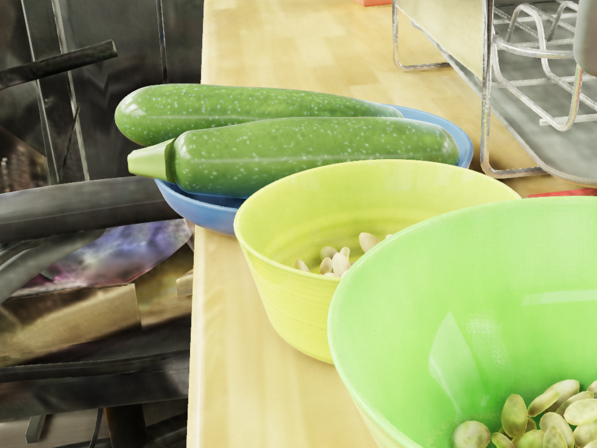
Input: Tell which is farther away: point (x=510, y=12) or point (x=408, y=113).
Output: Point (x=510, y=12) is the farther one.
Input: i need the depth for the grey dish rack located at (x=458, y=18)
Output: Maybe 50.3 cm.
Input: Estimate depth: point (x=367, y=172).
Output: Depth: 39.5 cm.
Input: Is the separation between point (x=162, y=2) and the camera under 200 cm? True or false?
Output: true
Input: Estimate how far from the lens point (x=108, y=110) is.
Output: That's 143.5 cm.
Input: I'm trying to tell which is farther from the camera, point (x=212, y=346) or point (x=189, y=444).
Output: Point (x=212, y=346), it's more distant.
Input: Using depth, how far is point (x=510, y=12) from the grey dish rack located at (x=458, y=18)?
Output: Just about 23.3 cm.
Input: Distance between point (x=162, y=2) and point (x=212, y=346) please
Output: 111.6 cm
